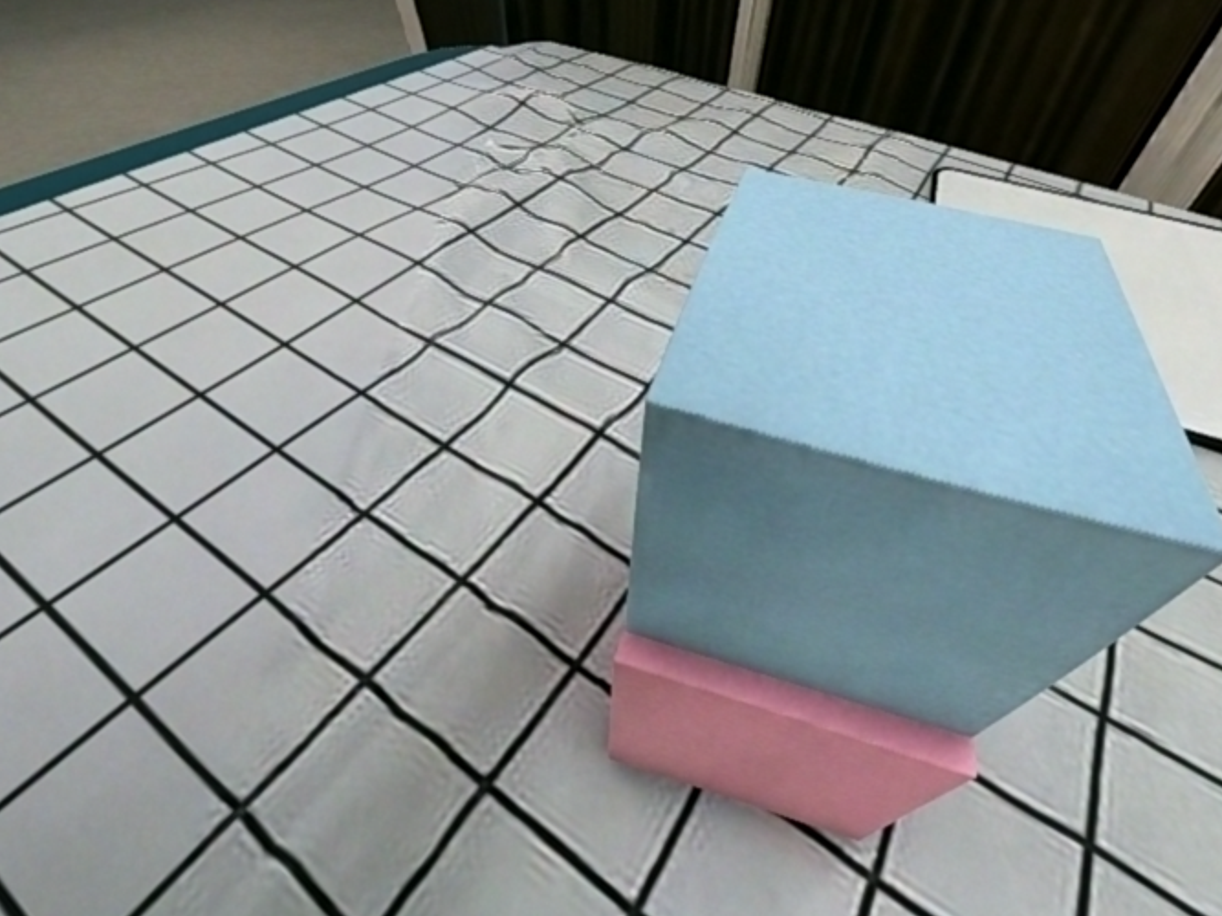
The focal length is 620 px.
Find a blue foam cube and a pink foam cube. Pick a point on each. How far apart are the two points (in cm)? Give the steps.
Blue foam cube: at (959, 380), depth ~ 8.7 cm
Pink foam cube: at (821, 775), depth ~ 13.7 cm
Offset across the image ~ 8.8 cm
Depth offset = 13.7 - 8.7 = 5.0 cm
Straight-line distance = sqrt(offset across the image**2 + depth offset**2) = sqrt(8.8**2 + 5.0**2) = 10.1 cm
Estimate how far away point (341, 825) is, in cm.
15.8
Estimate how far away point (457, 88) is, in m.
0.493
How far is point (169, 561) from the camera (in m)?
0.204
